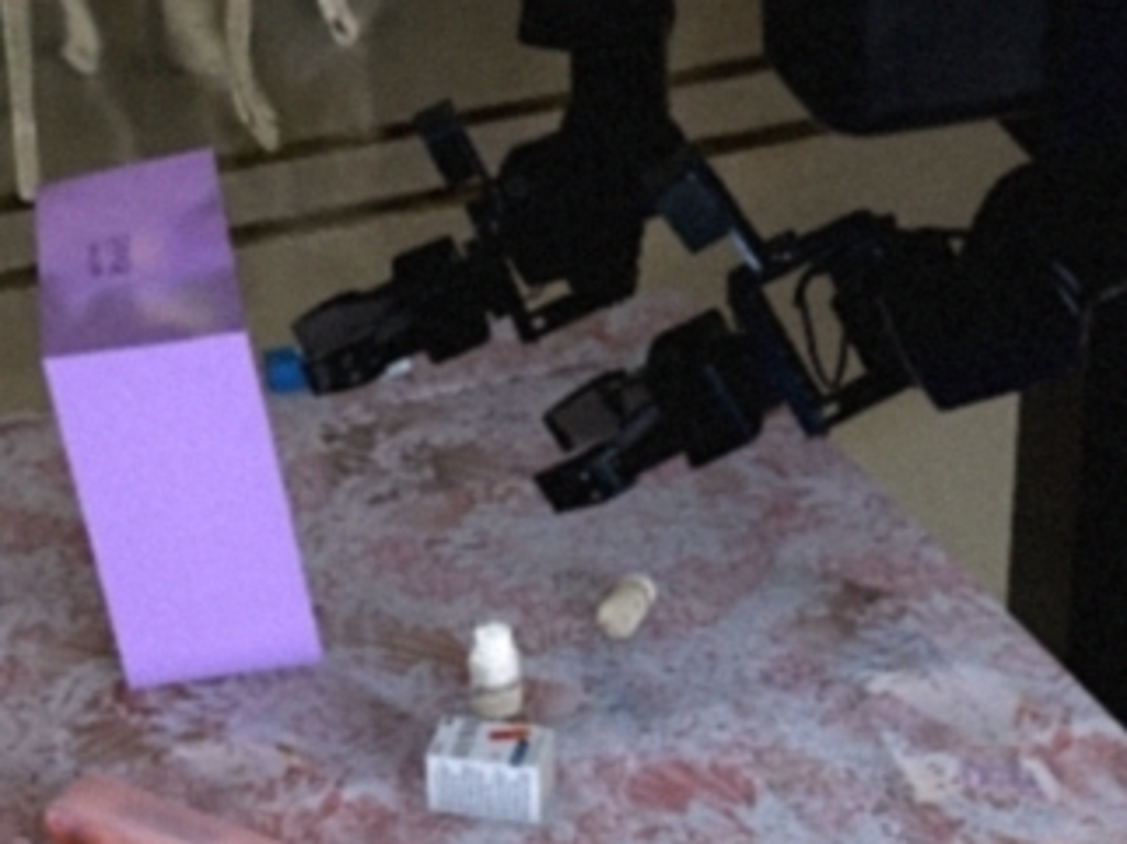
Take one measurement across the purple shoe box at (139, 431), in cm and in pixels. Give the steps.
Physical span ≈ 12.3 cm
Edges: (66, 447), (265, 404)
Apparent span = √((265 - 66)² + (447 - 404)²) = 204 px
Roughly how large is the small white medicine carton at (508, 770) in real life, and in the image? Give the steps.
Physical span ≈ 7.7 cm
Edges: (427, 762), (556, 776)
Apparent span = √((556 - 427)² + (776 - 762)²) = 130 px
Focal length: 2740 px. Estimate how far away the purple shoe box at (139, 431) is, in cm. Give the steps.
Distance from the camera = focal length × physical span / apparent span = 2740 × 12.3 / 204 = 165.2 cm
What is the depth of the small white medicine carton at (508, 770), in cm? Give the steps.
Distance from the camera = focal length × physical span / apparent span = 2740 × 7.7 / 130 = 162.3 cm
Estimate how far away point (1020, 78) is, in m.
1.711
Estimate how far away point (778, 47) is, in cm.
179.0
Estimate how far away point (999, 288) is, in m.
1.408
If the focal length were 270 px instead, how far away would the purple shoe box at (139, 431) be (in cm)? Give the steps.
Distance from the camera = focal length × physical span / apparent span = 270 × 12.3 / 204 = 16.3 cm
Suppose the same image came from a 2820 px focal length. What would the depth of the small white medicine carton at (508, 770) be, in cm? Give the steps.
Distance from the camera = focal length × physical span / apparent span = 2820 × 7.7 / 130 = 167.0 cm
